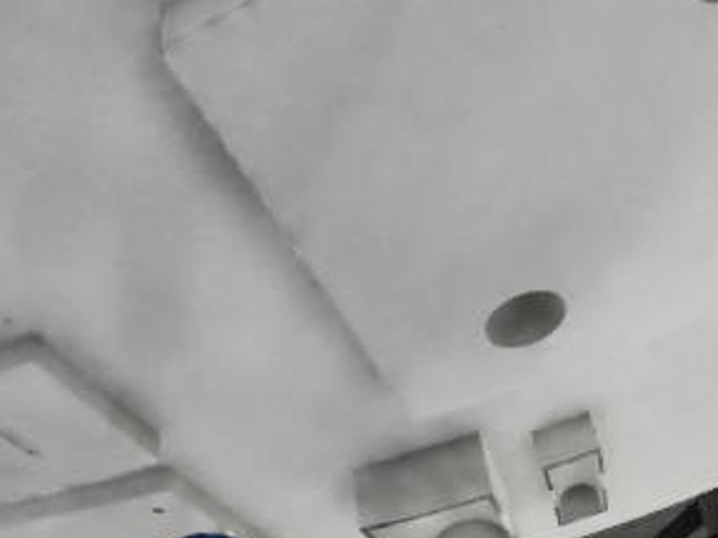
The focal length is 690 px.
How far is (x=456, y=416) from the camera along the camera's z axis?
184 millimetres

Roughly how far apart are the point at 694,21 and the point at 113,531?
0.202 meters

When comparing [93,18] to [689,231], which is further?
[689,231]

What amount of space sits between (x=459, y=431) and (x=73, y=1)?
14.9cm

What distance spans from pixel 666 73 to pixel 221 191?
0.249 feet

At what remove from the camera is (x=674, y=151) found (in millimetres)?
107

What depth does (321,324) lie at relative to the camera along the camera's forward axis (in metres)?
0.148

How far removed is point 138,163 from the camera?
11.0cm

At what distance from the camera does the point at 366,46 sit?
0.087 m

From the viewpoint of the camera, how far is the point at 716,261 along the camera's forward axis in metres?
0.130

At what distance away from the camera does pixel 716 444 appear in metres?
0.232

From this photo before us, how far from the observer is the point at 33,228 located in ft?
0.382

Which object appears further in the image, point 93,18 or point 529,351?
point 529,351

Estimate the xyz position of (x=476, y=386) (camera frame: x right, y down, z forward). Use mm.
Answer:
(26, 25, 149)

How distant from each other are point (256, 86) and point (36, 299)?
0.073m

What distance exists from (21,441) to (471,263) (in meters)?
0.118

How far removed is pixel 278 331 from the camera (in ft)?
0.484

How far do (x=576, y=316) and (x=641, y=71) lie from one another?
0.055 metres

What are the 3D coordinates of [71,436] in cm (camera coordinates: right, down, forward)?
(-6.8, 4.1, 15.3)

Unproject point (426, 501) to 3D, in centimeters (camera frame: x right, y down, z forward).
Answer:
(2.0, 6.3, 18.3)
